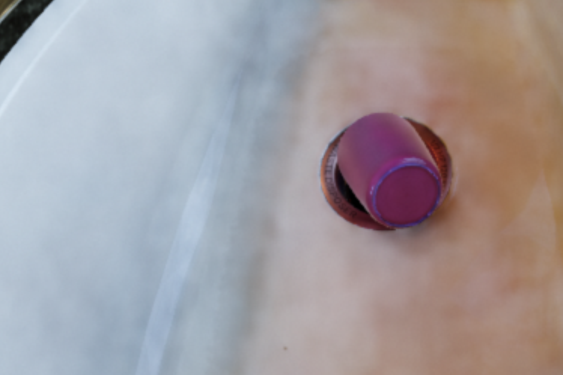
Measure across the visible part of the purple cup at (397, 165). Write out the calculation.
Actual size ≈ 6.2 cm
Endpoints: (354, 194), (425, 147)
Size in the image = √((425 - 354)² + (194 - 147)²) = 85 px
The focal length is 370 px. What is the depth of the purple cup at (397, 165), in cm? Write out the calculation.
Depth = focal length × actual size / size in the image = 370 × 6.2 / 85 = 27.0 cm
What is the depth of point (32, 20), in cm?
17.0
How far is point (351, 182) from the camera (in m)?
0.281
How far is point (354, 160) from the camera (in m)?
0.276
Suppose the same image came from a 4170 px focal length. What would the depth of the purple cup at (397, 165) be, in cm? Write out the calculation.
Depth = focal length × actual size / size in the image = 4170 × 6.2 / 85 = 304.2 cm
